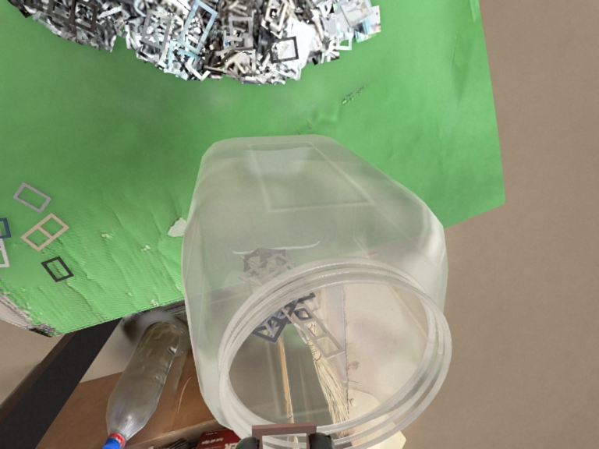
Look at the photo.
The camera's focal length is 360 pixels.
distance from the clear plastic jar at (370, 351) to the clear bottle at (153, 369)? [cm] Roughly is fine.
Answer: About 61 cm
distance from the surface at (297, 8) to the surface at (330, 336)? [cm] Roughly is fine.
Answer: About 21 cm
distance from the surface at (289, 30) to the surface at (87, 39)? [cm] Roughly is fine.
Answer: About 12 cm
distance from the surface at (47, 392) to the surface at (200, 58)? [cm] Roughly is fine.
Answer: About 43 cm
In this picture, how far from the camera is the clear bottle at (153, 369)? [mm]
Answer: About 687 mm
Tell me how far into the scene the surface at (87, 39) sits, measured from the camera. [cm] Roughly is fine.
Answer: About 22 cm
